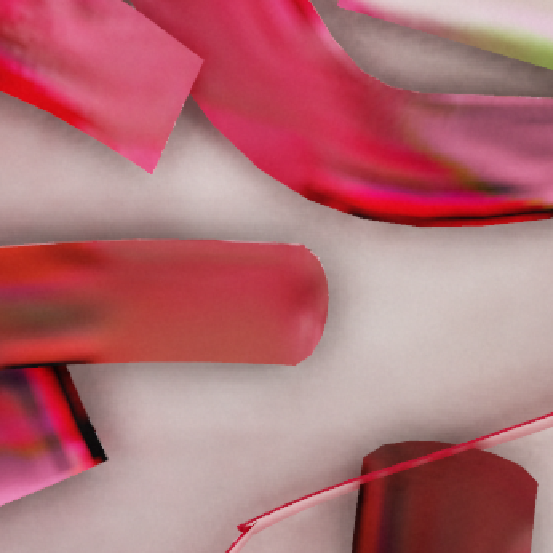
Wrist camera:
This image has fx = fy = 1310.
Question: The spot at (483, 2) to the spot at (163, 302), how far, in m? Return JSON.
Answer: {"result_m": 0.044}

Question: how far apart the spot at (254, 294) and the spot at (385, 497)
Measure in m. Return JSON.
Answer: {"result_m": 0.028}

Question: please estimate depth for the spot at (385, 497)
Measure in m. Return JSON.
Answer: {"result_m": 0.140}

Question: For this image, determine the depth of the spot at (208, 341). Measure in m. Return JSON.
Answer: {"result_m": 0.129}

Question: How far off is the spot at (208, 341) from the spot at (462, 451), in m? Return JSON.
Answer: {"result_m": 0.031}

